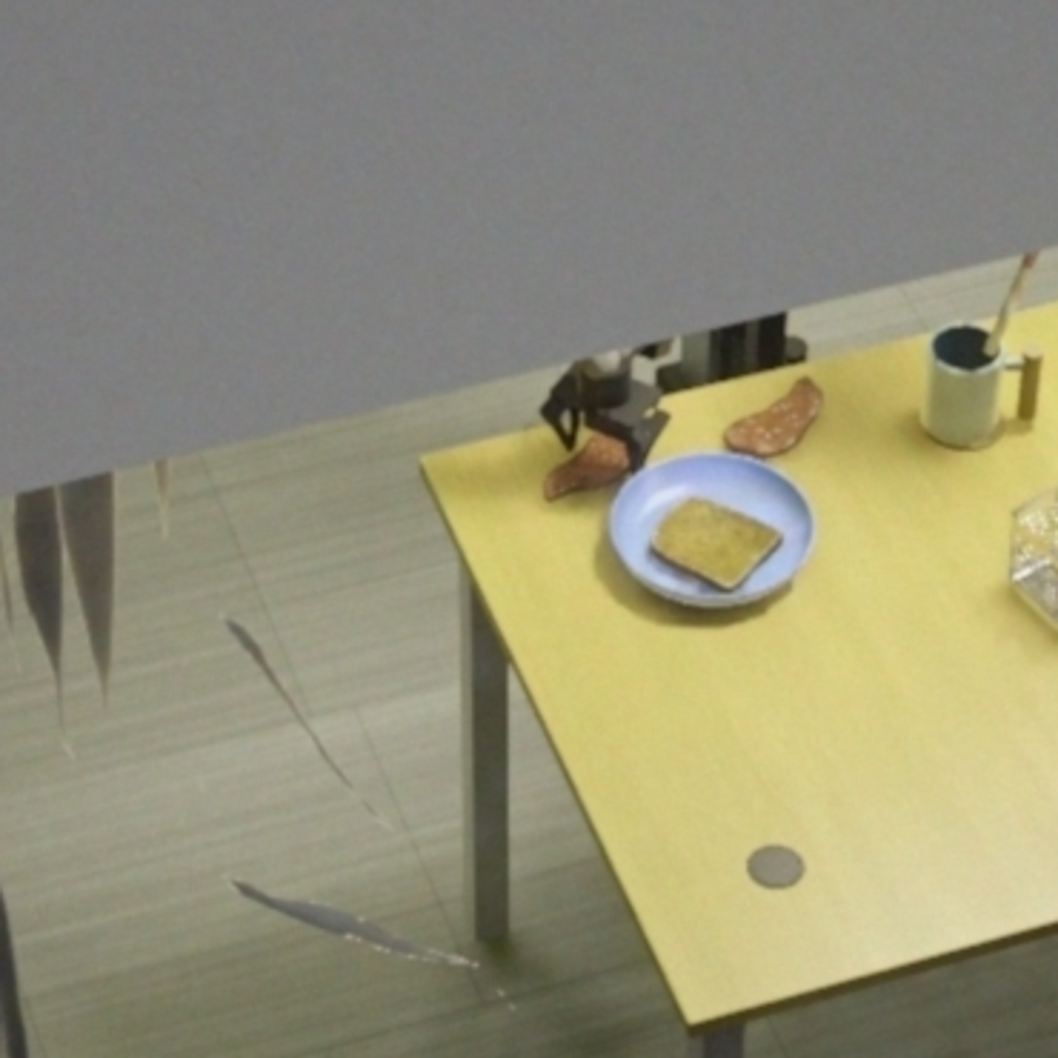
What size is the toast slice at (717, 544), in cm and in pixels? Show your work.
Actual size ≈ 11.7 cm
Opposite edges: (663, 517), (760, 566)
Apparent size = √((760 - 663)² + (566 - 517)²) = 109 px
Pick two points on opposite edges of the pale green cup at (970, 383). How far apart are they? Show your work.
Actual size ≈ 12.5 cm
Opposite edges: (924, 380), (1040, 388)
Apparent size = √((1040 - 924)² + (388 - 380)²) = 116 px
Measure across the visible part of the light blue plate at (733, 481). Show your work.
Actual size ≈ 21.0 cm
Opposite edges: (609, 529), (814, 529)
Apparent size = 814 - 609 = 205 px
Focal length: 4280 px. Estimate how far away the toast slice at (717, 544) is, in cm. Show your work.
Depth = focal length × actual size / apparent size = 4280 × 11.7 / 109 = 459.4 cm
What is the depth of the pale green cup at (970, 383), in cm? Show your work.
Depth = focal length × actual size / apparent size = 4280 × 12.5 / 116 = 461.2 cm
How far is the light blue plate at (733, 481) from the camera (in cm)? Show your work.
Depth = focal length × actual size / apparent size = 4280 × 21.0 / 205 = 438.4 cm
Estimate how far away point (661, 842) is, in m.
4.12
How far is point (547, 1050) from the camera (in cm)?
484.9
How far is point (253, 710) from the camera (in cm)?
521.1
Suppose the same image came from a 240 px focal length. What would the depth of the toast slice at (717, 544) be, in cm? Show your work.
Depth = focal length × actual size / apparent size = 240 × 11.7 / 109 = 25.8 cm
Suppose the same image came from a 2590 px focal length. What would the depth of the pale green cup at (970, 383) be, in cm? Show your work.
Depth = focal length × actual size / apparent size = 2590 × 12.5 / 116 = 279.1 cm
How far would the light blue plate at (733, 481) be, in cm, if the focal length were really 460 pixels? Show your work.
Depth = focal length × actual size / apparent size = 460 × 21.0 / 205 = 47.1 cm
